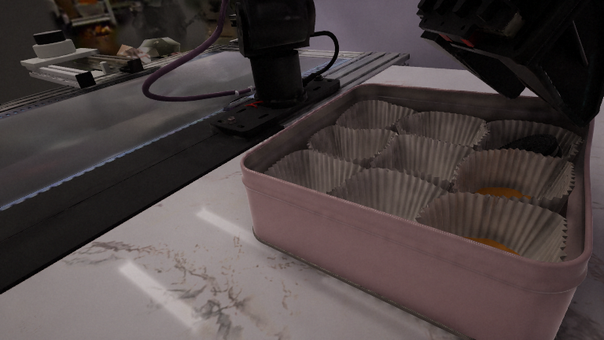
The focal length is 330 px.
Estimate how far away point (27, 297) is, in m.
0.211
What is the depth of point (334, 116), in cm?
30.5
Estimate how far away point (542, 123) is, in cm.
25.4
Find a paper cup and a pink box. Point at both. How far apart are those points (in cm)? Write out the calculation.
Paper cup: at (418, 160), depth ≈ 26.5 cm
Pink box: at (406, 278), depth ≈ 16.2 cm
Difference in the image plane ≈ 7.4 cm
Depth difference = 26.5 - 16.2 = 10.3 cm
Total distance = sqrt(difference in the image plane^2 + depth difference^2) = sqrt(7.4^2 + 10.3^2) = 12.7 cm
